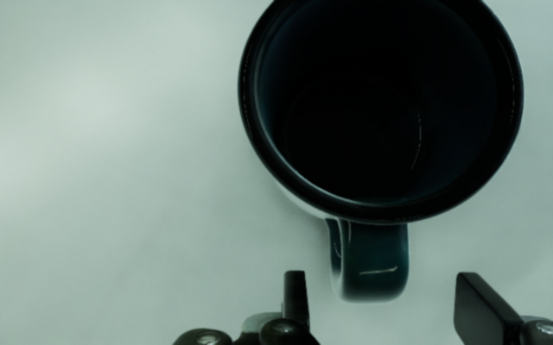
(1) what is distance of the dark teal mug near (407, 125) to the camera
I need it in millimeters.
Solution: Around 247 millimeters.
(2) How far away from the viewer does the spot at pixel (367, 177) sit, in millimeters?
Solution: Around 243 millimeters.
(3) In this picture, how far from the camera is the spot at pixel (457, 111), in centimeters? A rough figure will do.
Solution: Around 21 centimeters.
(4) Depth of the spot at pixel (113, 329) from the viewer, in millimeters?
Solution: Around 244 millimeters.
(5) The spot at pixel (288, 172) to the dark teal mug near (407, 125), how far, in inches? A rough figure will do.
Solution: Around 4 inches.
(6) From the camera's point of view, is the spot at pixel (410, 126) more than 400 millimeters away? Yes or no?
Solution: No.
